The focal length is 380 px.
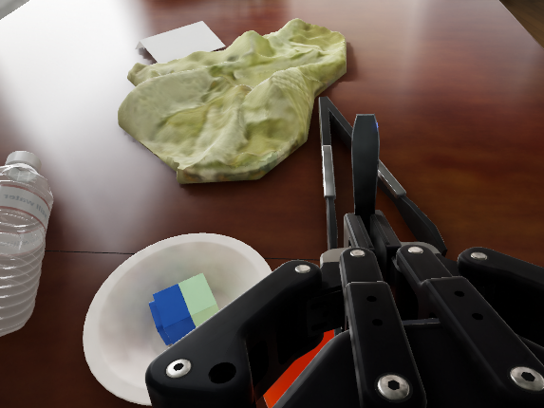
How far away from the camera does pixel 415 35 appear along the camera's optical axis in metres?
0.676

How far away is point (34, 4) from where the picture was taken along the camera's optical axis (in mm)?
899

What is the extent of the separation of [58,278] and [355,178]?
30.6 cm

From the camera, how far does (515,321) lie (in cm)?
11.4

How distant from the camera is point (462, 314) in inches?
3.34

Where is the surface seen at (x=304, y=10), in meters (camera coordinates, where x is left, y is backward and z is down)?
(-0.068, -0.791, -0.396)

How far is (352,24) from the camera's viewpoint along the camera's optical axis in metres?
0.728

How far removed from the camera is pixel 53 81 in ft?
2.055

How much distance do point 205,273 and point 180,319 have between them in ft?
0.202

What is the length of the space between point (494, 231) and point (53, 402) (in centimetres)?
38.4

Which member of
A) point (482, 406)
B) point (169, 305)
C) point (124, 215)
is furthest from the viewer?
point (124, 215)

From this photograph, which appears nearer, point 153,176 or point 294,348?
point 294,348

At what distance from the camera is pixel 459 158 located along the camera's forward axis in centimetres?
42.7

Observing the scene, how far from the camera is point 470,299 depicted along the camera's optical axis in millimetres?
90

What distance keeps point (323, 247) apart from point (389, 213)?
0.261ft

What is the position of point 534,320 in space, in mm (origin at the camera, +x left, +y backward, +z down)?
(-74, -102, 33)

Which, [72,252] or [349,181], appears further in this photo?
[349,181]
